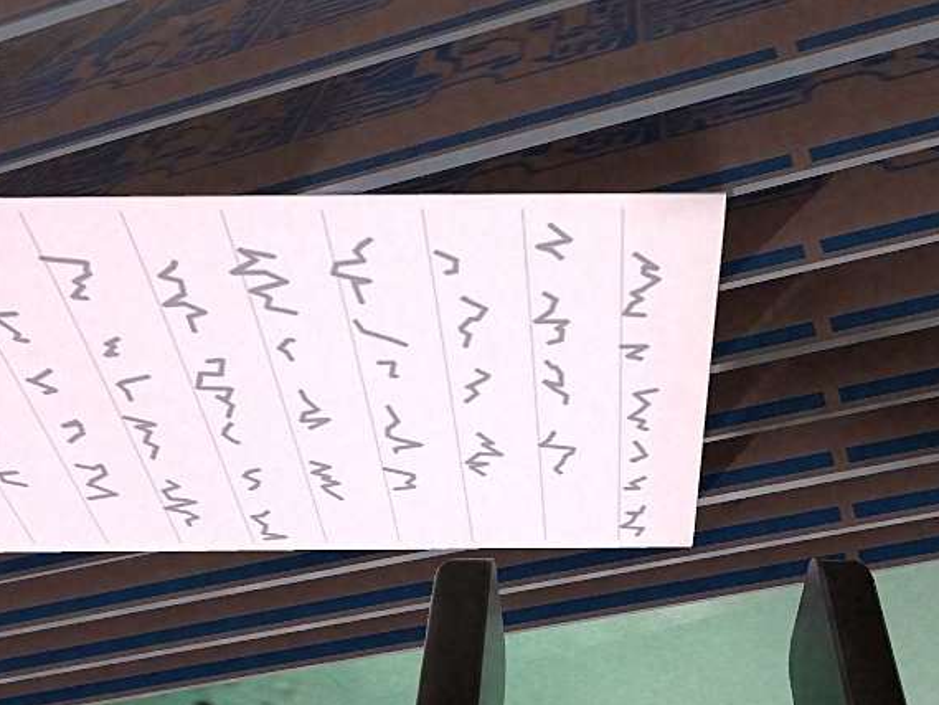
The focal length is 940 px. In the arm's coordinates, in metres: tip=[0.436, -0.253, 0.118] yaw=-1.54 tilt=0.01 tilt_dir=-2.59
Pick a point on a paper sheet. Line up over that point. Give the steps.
Paper sheet: pixel (172, 378)
Going straight down, the gripper lands at: (638, 377)
Error right in the picture ≈ -0.071 m
Error up in the picture ≈ 0.000 m
Picture right, in the arm's axes = (cos(yaw), sin(yaw)) = (cos(-1.54), sin(-1.54)) = (0.031, -1.000)
Picture up, in the arm's axes = (-sin(yaw), cos(yaw)) = (1.000, 0.031)
Move = error right × picture right + error up × picture up = -0.071 × (0.031, -1.000) + 0.000 × (1.000, 0.031) = (-0.002, 0.071) m
New position = tip + move = (0.436, -0.253) + (-0.002, 0.071) = (0.434, -0.182) m
Distance to move = √((-0.002)² + 0.071²) = 0.071 m
Already lined up (within 0.02 m)? 0.071 ≥ 0.02, so no
